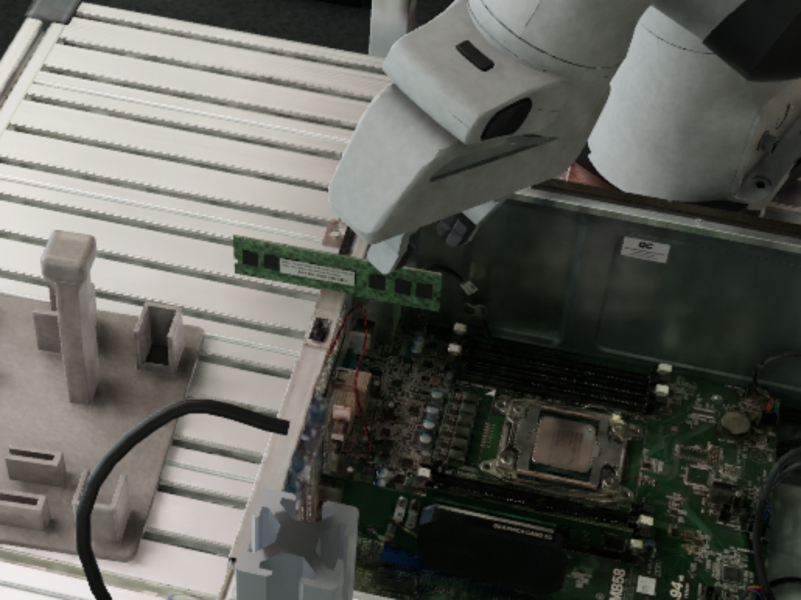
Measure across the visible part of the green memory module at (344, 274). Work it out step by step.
Actual span ~ 12.9 cm
Endpoints: (233, 253), (439, 292)
Span in pixels = sqrt((439 - 233)**2 + (292 - 253)**2) = 210 px
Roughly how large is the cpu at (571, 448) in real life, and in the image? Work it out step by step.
Actual span ~ 4.8 cm
Endpoints: (528, 440), (598, 454)
Span in pixels = sqrt((598 - 528)**2 + (454 - 440)**2) = 71 px
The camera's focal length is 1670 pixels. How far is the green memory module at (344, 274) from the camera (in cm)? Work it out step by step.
Distance = focal length * actual span / span in pixels = 1670 * 12.9 / 210 = 102.6 cm
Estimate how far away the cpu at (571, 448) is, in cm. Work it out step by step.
Distance = focal length * actual span / span in pixels = 1670 * 4.8 / 71 = 112.9 cm
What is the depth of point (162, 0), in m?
2.790
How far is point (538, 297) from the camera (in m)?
1.178
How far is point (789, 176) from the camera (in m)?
1.346
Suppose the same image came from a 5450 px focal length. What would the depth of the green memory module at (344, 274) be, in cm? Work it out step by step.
Distance = focal length * actual span / span in pixels = 5450 * 12.9 / 210 = 334.8 cm
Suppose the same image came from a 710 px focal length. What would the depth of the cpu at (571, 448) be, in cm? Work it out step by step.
Distance = focal length * actual span / span in pixels = 710 * 4.8 / 71 = 48.0 cm
